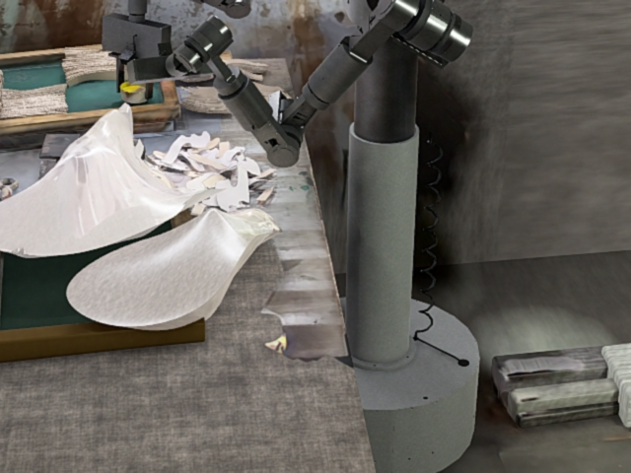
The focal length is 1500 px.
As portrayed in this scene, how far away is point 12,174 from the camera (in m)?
3.39

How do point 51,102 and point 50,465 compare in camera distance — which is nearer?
point 50,465

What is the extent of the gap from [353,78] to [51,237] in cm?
66.9

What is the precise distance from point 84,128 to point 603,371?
1.51 metres

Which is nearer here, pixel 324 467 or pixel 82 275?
pixel 324 467

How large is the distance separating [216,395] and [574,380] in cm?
156.3

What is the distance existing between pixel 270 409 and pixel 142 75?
74.9 centimetres

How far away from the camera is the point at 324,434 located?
2595mm

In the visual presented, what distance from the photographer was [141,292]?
2.79 meters

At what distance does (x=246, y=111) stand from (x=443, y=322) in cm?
110.9

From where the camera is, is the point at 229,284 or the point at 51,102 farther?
the point at 51,102

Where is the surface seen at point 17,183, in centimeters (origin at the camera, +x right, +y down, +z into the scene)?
(-65.9, -11.7, 333.2)

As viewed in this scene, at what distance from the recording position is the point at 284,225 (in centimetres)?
319.8

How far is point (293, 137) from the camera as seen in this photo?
10.005 feet

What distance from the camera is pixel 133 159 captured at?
125.87 inches

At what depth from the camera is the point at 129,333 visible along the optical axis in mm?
2782

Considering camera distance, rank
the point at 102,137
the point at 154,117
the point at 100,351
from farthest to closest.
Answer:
the point at 154,117
the point at 102,137
the point at 100,351

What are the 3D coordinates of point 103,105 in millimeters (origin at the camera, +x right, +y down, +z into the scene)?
(-512, -315, 3633)

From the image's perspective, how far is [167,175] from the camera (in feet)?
10.94

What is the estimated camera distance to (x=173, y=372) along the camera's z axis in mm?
2740

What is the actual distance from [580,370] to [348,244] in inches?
32.40

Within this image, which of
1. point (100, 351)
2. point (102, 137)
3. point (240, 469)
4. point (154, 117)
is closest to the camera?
point (240, 469)

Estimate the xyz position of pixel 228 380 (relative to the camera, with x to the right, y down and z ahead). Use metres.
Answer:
(-0.158, 0.261, 2.722)
